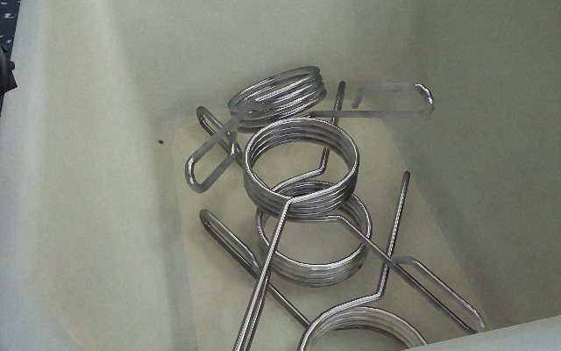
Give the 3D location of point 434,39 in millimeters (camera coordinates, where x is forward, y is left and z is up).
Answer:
(300, -83, 74)

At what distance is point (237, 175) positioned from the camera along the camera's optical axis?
0.32 meters

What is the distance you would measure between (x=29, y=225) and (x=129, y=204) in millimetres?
104

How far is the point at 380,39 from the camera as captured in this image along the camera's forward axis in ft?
1.13

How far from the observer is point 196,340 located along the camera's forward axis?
0.820ft

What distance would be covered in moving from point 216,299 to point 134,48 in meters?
0.14

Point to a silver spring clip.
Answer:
(345, 311)

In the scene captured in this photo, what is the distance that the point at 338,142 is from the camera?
11.49 inches

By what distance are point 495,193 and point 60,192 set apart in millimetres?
198

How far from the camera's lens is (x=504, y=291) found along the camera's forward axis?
0.26 metres

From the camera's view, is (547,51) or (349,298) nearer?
(547,51)

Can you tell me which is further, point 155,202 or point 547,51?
point 155,202

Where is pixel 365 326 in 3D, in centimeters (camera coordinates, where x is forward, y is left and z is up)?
(25.1, -3.8, -6.8)

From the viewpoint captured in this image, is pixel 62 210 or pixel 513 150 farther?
pixel 513 150

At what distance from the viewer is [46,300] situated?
102 millimetres

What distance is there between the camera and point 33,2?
0.548 feet

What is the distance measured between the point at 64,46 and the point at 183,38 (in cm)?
16.0

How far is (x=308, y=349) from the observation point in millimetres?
236
